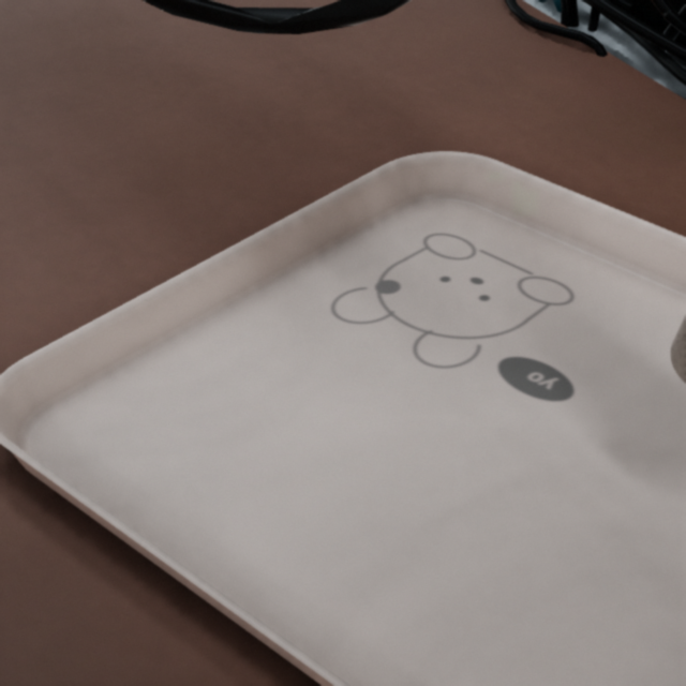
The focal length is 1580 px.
Give the depth of the spot at pixel (20, 521) relative to the camera. Tell me briefly.
Maybe 0.450 m.

I'd like to know which is nearer the camera: the spot at pixel (417, 591) or the spot at pixel (153, 415). Tell me briefly.
The spot at pixel (417, 591), I think.

Identify the one closer to the camera: the spot at pixel (657, 293) or the spot at pixel (659, 522). Tell me briefly.
It's the spot at pixel (659, 522).

which of the spot at pixel (658, 151) and the spot at pixel (321, 580) does the camera see from farther away
Tell me briefly.
That's the spot at pixel (658, 151).

Distance from the spot at pixel (153, 415) to the spot at pixel (417, 591)? Tell me briefly.
Somewhere around 0.111 m.

How far would I have to move to get from the spot at pixel (659, 522) to the spot at pixel (20, 521) in a straight line? Tell me briefly.
About 0.180 m apart.

